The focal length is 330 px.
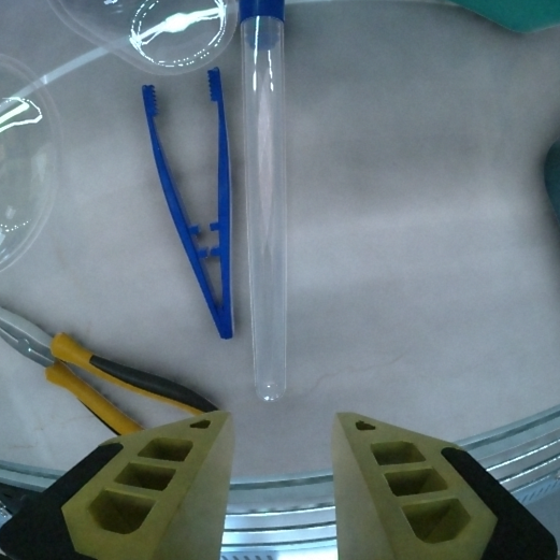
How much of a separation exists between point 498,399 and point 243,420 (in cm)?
14.5

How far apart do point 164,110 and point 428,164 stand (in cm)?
9.9

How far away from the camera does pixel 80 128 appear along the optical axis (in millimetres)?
103

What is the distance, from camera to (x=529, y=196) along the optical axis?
0.113 metres

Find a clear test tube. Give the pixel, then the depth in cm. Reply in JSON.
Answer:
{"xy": [270, 82], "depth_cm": 8.9}

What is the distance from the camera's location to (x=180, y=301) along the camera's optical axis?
0.129 meters

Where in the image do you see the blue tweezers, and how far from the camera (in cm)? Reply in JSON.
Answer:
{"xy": [221, 313], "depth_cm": 12.2}

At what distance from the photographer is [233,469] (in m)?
0.166

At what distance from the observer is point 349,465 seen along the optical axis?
0.064 metres

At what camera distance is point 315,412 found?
0.150 meters

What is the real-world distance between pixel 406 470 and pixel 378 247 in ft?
0.281

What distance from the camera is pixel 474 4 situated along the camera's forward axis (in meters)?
0.078

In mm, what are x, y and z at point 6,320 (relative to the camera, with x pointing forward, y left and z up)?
(118, 130, -17)

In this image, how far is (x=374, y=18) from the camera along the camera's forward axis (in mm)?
91

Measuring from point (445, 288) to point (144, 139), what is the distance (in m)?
0.133

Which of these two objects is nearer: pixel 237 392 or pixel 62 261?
pixel 62 261

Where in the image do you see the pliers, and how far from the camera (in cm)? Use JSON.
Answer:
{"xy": [10, 328], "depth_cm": 11.9}

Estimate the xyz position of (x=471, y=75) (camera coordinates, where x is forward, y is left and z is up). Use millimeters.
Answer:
(97, -75, 82)

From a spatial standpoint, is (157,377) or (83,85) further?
(157,377)
